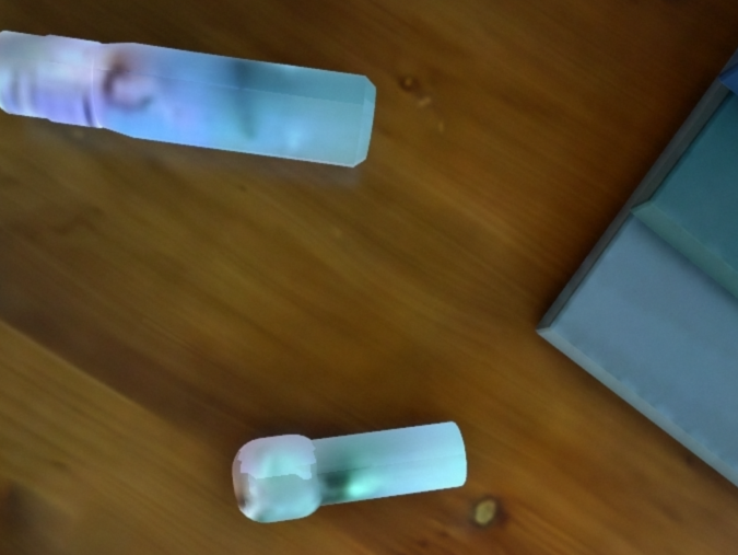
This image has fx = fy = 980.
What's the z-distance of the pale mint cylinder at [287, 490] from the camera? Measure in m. Around 0.409 m.
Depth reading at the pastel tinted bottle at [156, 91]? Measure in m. Its depth is about 0.415 m.
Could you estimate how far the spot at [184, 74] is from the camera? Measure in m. About 0.416 m.
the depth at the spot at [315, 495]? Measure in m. 0.414 m, roughly.
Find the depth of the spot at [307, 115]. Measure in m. Roughly 0.420 m from the viewpoint.
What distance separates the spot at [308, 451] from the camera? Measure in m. Close to 0.416 m.
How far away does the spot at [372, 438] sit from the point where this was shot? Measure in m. Maybe 0.427 m.
